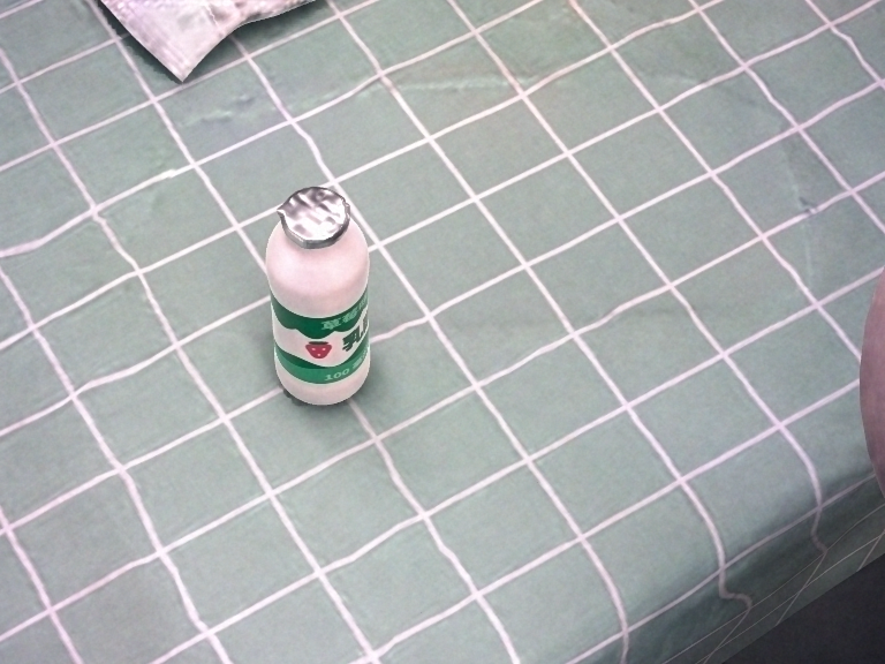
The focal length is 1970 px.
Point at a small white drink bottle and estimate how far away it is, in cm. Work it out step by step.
Location: (314, 312)
Endpoints: (269, 295), (367, 295)
Size in the image = 367 - 269 = 98 px
Real size: about 3.6 cm
Distance from the camera = focal length * real size / size in the image = 1970 * 3.6 / 98 = 72.4 cm
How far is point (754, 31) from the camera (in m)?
0.887
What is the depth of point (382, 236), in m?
0.826
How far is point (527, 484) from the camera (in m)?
0.770
